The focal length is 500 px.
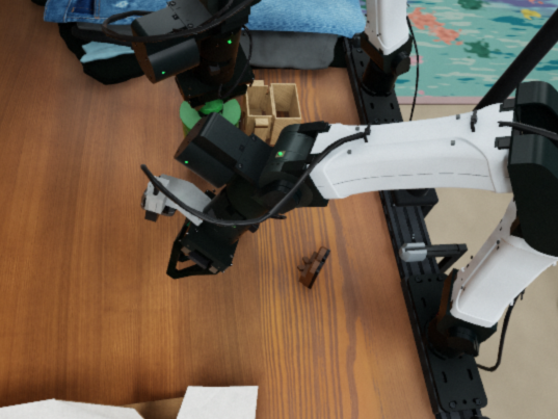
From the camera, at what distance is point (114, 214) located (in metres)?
0.796

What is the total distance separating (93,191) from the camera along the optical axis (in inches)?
31.96

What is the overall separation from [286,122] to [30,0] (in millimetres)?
599

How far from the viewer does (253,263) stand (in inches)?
30.94

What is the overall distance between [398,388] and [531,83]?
0.479m

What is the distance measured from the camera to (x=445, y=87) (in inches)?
83.01

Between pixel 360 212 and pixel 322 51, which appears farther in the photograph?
pixel 322 51

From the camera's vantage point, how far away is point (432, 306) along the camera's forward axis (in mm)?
759

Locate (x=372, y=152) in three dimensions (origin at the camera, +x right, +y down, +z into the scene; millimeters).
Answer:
(84, -51, 445)

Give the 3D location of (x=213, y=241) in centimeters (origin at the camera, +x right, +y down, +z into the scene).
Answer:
(-7.8, 3.8, 60.1)

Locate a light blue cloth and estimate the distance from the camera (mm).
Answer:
(105, 52), 918 mm

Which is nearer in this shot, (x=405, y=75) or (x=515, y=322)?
(x=515, y=322)

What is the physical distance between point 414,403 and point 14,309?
576mm

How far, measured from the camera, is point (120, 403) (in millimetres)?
660

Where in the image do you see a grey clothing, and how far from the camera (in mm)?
(269, 47), 995 mm

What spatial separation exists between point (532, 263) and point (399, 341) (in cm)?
31.8

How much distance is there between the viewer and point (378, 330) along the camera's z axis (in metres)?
0.759

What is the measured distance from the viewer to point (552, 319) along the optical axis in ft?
5.353

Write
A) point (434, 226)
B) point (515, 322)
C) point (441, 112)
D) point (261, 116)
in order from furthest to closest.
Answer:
1. point (441, 112)
2. point (434, 226)
3. point (515, 322)
4. point (261, 116)
